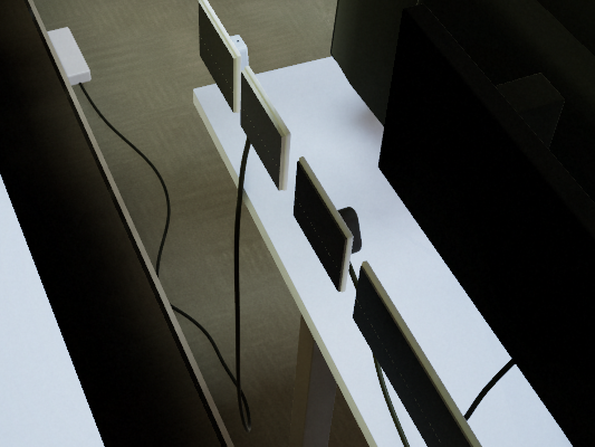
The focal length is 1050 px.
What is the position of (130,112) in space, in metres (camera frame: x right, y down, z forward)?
(-0.401, -0.266, 2.507)

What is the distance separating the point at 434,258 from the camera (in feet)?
4.313

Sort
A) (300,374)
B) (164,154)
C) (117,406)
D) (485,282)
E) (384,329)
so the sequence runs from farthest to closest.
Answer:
(164,154) > (117,406) > (300,374) > (384,329) > (485,282)

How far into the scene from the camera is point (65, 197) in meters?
2.318

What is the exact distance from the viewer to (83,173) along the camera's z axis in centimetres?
236.7

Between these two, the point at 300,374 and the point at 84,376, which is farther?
the point at 84,376

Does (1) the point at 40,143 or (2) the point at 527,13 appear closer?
(2) the point at 527,13

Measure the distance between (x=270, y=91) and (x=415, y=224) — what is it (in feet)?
1.018

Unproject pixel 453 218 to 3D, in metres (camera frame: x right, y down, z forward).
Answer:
(0.113, -0.004, 0.755)

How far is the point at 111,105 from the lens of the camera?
251.9 cm

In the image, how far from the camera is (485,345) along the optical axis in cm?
123.1

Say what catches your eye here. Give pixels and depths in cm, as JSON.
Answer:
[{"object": "black power cable", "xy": [390, 406], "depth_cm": 110.0}]

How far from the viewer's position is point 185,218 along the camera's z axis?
2.295 meters

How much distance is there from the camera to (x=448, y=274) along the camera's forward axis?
1299mm

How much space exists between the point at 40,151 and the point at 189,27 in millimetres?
564

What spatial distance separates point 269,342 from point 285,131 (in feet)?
3.476

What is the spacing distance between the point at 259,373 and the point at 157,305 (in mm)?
263

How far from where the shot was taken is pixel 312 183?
3.421 feet
